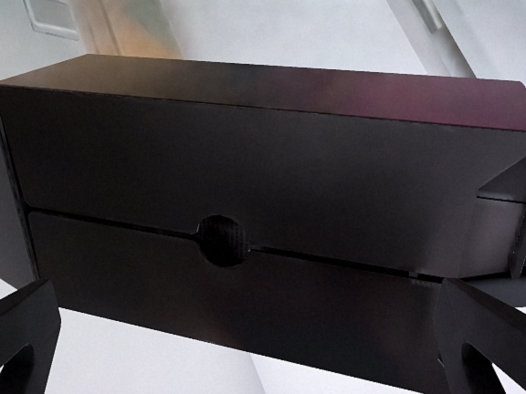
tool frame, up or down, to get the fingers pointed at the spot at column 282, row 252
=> It's down in the gripper's frame.
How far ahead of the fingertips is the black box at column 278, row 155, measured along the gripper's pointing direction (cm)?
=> 4.6 cm or so.
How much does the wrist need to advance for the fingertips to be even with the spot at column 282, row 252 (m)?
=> Around 0.064 m to go.
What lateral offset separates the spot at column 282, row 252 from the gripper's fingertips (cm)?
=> Just about 1.4 cm to the right.
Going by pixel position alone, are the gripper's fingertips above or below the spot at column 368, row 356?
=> In the image, the gripper's fingertips are above the spot at column 368, row 356.
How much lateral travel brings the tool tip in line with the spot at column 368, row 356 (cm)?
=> My estimate is 4.3 cm to the right.
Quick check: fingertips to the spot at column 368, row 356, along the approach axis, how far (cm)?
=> About 3.2 cm, forward only.
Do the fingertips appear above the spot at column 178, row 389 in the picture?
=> Yes.
